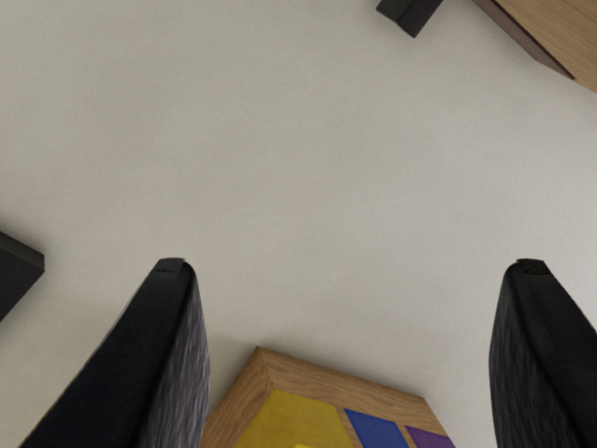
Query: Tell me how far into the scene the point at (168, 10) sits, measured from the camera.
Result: around 24.9 cm
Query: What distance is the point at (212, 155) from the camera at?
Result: around 28.1 cm
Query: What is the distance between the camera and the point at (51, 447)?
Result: around 6.9 cm
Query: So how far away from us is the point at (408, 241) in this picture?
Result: around 33.1 cm
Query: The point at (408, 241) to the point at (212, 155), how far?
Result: around 10.3 cm
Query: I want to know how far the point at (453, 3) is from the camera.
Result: around 27.9 cm
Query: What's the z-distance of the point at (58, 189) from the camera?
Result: around 26.9 cm
